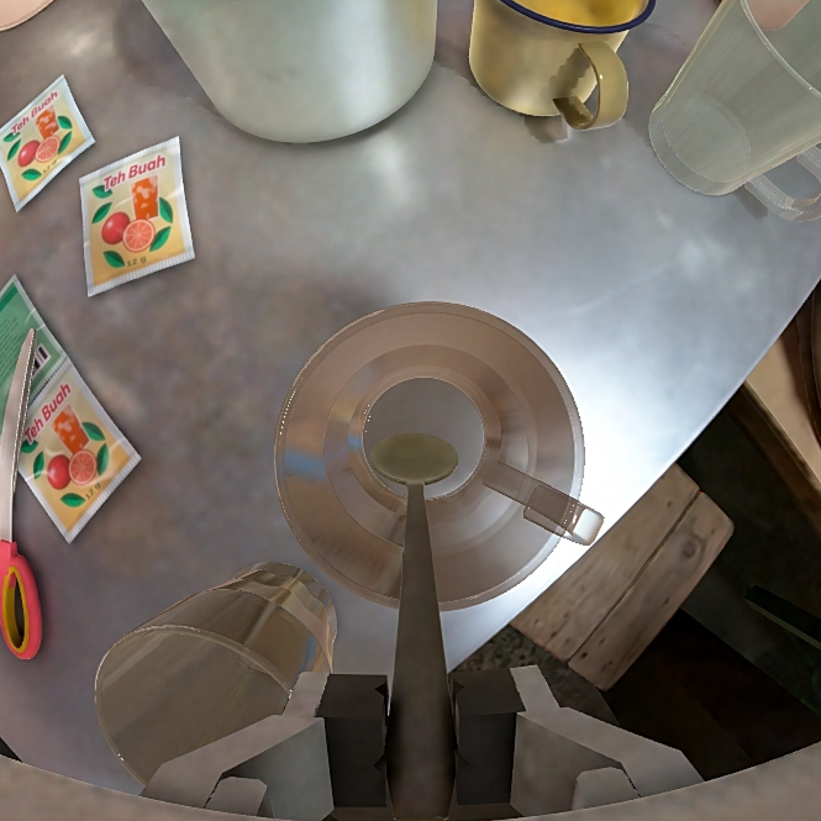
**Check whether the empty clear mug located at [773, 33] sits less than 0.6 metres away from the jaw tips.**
yep

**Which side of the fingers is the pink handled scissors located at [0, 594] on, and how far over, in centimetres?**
Estimate: 25.0 centimetres left.

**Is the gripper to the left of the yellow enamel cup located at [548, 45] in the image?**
yep

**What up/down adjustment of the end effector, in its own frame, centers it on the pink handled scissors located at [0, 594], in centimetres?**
It's 5.7 centimetres down.

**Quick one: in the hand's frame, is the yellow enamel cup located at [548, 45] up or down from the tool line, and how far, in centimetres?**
You'd move 20.6 centimetres up.

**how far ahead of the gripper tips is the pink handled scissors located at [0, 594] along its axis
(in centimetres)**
About 15.4 centimetres, forward only.

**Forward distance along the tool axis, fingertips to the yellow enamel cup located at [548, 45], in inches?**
3.7 inches or so.

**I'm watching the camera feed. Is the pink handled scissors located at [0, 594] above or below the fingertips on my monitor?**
In the photo, the pink handled scissors located at [0, 594] is above the fingertips.

